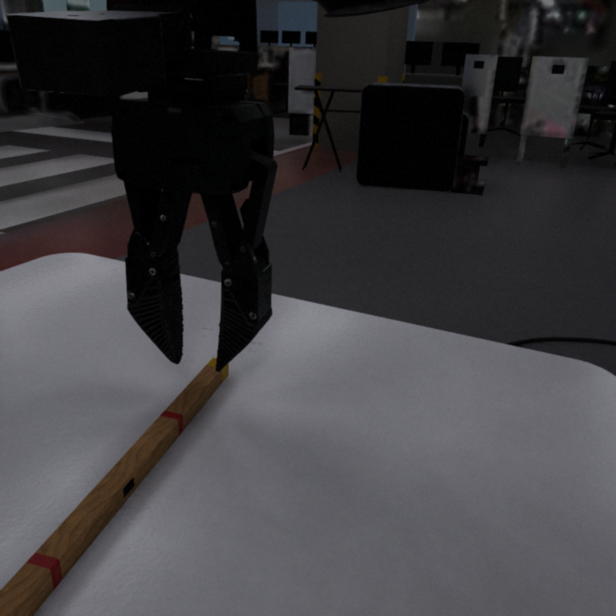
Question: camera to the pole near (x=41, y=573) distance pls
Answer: Around 25.9 centimeters

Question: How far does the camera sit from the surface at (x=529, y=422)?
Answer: Around 40.9 centimeters

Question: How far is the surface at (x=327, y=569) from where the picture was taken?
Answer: Around 28.5 centimeters

